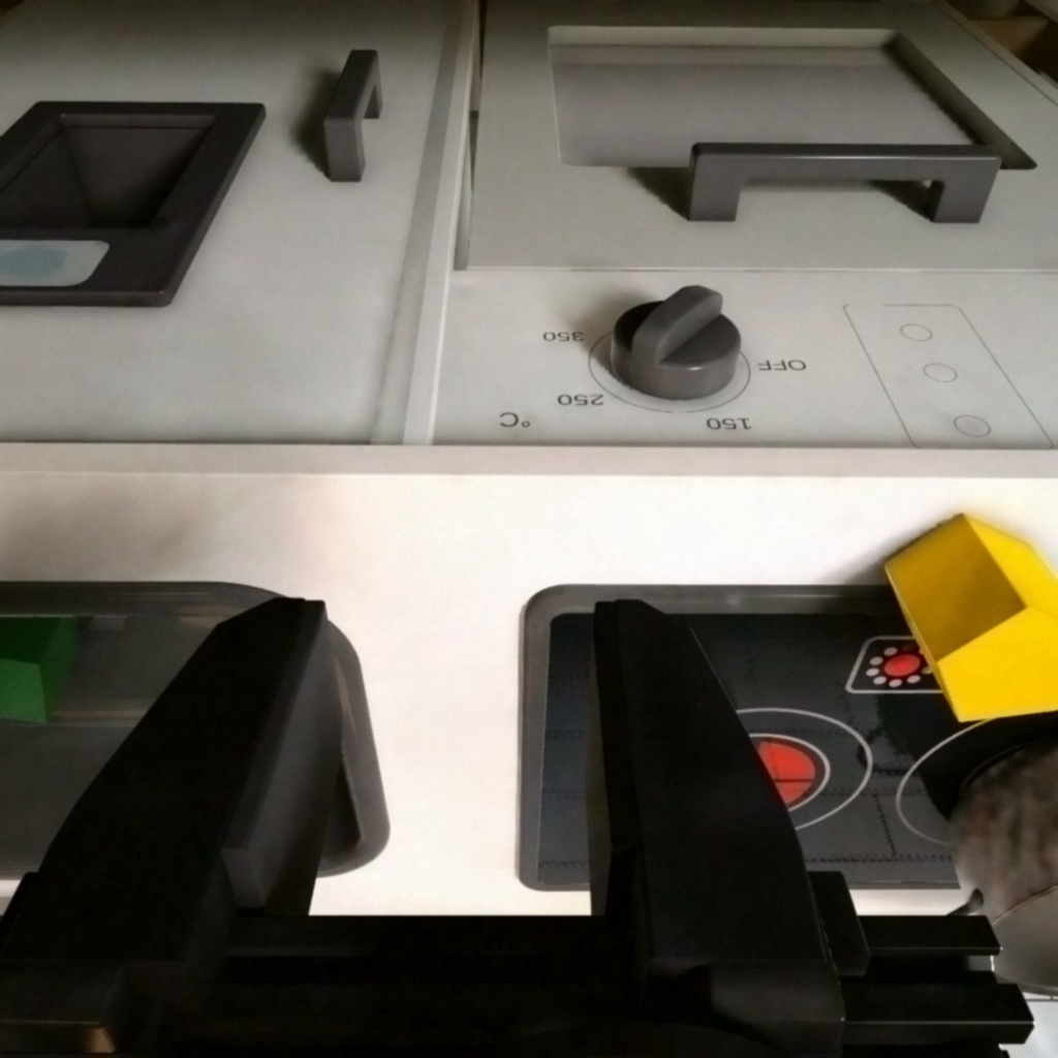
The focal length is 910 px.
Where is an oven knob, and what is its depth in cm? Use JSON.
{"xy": [659, 361], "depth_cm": 26.6}
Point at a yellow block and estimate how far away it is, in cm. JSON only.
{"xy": [1007, 659], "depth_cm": 22.3}
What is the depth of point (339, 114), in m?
0.370
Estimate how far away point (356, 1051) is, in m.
0.077
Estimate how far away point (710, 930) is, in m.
0.070
